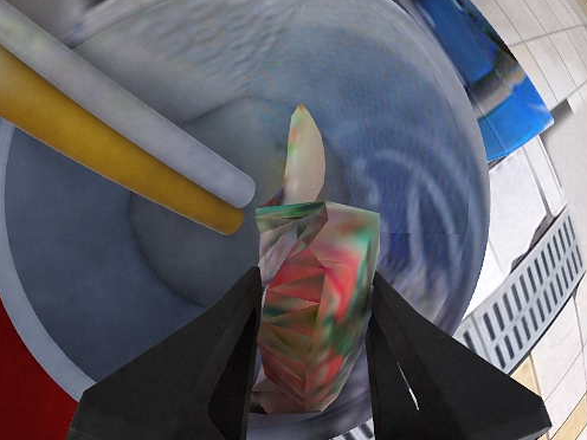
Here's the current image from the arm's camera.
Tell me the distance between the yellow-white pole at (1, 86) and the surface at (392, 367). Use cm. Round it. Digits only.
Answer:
19
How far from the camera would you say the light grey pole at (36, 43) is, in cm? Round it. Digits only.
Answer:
9
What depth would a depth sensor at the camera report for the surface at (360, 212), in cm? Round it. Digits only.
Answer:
9
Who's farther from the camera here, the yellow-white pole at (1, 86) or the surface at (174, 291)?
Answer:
surface at (174, 291)
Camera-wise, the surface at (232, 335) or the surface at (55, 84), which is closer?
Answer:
surface at (232, 335)
